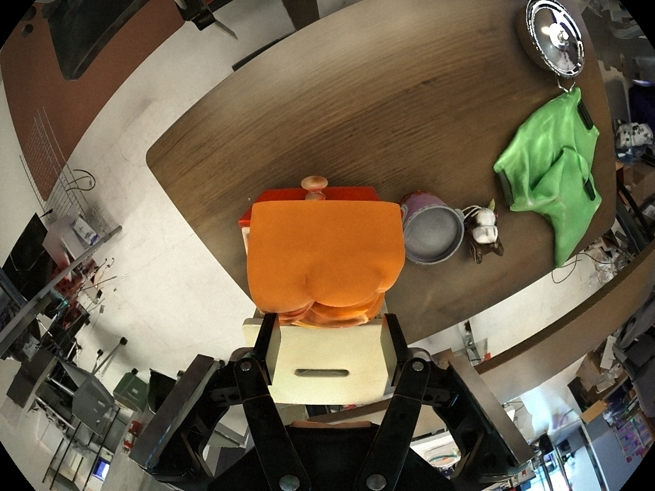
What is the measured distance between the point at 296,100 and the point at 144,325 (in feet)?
6.226

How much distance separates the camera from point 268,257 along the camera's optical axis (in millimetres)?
147

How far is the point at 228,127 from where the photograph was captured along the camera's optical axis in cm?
24.7

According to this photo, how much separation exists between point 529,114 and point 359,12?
22.5 centimetres

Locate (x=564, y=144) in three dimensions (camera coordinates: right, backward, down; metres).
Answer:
(0.307, -0.223, -0.131)

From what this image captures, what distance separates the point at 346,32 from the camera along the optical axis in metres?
0.198

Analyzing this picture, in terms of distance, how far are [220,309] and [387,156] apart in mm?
1322

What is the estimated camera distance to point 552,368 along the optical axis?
0.838 feet

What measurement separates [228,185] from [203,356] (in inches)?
8.67

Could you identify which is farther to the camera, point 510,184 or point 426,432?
point 426,432

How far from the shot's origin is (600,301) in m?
0.193

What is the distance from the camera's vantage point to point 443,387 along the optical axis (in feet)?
0.314

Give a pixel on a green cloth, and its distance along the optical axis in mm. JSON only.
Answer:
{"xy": [570, 135], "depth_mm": 214}

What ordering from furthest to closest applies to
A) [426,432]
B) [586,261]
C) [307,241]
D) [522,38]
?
[586,261] > [426,432] > [522,38] > [307,241]

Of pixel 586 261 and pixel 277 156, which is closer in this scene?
pixel 277 156

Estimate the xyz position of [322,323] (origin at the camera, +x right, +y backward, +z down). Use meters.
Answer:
(-0.004, -0.201, 0.062)

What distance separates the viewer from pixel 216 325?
139.5 centimetres

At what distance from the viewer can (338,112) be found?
0.240 meters

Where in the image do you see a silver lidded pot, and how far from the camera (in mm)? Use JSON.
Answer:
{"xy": [551, 52], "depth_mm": 155}
